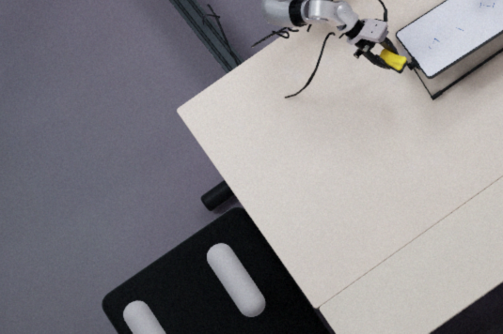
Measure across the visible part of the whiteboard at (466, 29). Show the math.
Actual size ≈ 18.1 cm
Endpoints: (445, 0), (488, 60)
Size in pixels = sqrt((488 - 445)^2 + (60 - 0)^2) = 74 px
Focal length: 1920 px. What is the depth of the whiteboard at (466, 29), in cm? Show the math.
Depth = focal length * actual size / size in pixels = 1920 * 18.1 / 74 = 469.6 cm
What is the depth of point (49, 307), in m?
5.383
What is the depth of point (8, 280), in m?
5.413
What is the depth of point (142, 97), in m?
5.471
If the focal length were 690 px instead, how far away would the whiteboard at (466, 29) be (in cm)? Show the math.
Depth = focal length * actual size / size in pixels = 690 * 18.1 / 74 = 168.8 cm
